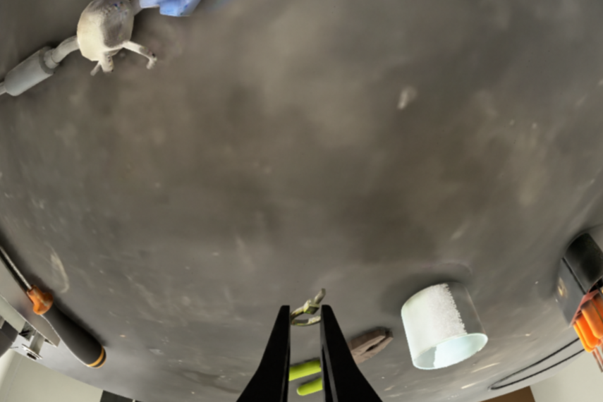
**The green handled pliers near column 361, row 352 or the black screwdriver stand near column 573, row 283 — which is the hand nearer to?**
The green handled pliers.

